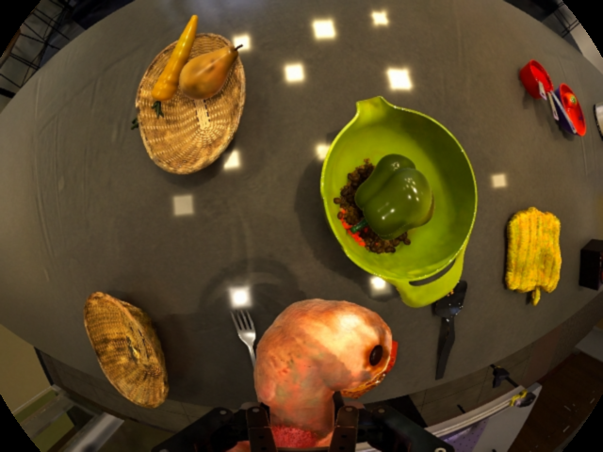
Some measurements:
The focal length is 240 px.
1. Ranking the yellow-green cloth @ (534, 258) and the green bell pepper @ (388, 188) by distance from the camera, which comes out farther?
The yellow-green cloth.
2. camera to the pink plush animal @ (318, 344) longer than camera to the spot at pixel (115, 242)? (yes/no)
No.
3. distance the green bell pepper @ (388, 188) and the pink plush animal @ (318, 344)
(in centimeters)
Roughly 17 cm.
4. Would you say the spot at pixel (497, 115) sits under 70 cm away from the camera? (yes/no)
Yes.
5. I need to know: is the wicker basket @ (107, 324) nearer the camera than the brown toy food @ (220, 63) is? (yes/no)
No.
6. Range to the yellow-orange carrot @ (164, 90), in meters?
Roughly 0.26 m.
